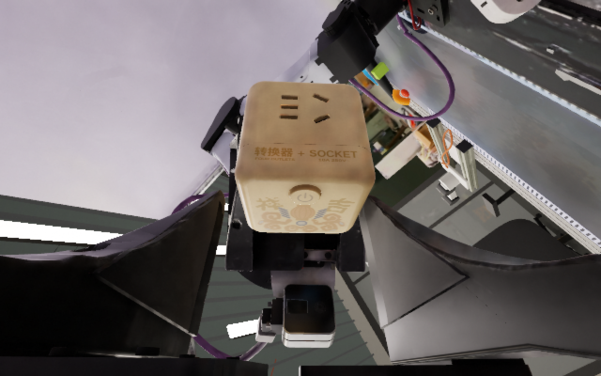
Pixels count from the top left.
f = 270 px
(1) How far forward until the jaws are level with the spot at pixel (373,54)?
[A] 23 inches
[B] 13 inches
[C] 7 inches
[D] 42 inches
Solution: [B]
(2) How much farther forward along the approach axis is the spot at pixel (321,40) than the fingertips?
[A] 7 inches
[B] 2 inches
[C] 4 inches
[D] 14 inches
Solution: [D]
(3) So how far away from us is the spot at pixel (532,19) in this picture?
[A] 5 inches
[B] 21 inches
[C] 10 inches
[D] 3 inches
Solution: [C]
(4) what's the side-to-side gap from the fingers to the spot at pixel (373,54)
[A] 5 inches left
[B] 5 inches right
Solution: [B]
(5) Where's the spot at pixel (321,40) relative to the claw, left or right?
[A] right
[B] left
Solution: [A]
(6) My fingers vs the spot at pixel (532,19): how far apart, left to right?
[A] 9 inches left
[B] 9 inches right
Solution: [B]
